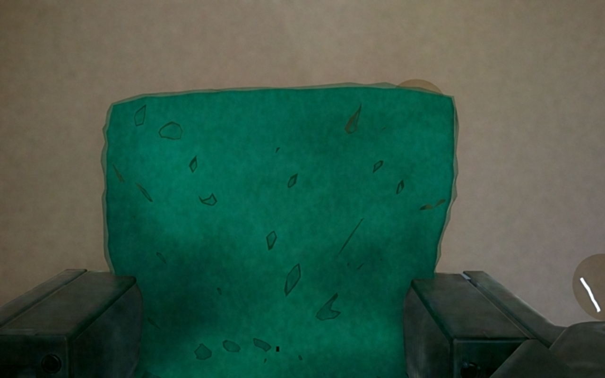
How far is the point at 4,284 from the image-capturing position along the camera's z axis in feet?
0.654

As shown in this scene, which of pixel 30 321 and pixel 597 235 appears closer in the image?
pixel 30 321

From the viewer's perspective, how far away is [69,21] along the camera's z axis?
22.5cm

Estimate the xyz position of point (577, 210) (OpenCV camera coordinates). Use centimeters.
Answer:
(7.8, 0.6, 20.7)

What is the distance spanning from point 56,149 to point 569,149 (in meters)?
0.150

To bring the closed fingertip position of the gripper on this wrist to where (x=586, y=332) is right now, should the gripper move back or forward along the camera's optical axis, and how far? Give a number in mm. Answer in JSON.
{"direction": "back", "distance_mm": 66}

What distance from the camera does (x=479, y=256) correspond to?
0.203 meters

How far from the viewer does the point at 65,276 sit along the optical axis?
137mm

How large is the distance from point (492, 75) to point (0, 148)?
0.484ft

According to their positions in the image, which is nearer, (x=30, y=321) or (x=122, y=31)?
(x=30, y=321)

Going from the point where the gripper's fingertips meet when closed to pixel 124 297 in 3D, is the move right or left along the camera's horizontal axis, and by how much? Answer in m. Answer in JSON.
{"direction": "left", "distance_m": 0.025}

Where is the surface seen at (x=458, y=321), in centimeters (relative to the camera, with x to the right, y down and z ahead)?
(2.3, 1.9, 10.5)

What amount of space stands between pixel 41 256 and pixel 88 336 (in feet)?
0.352

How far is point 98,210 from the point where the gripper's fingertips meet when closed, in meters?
0.080

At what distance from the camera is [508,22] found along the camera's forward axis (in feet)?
0.743

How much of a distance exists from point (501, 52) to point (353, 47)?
0.046m

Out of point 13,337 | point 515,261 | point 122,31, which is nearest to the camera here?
point 13,337

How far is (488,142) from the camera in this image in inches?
8.41

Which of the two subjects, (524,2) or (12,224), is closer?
(12,224)

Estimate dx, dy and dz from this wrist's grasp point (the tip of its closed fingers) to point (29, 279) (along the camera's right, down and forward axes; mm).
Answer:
(-70, 0, 51)

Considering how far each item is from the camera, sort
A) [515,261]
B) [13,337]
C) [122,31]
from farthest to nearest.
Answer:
[122,31], [515,261], [13,337]

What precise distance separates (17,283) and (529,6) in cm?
17.3

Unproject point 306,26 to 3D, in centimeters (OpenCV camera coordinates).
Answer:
(0.1, -5.0, 22.5)

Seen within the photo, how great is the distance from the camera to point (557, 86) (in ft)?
0.721

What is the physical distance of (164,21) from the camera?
8.88 inches

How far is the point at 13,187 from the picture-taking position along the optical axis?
0.208m
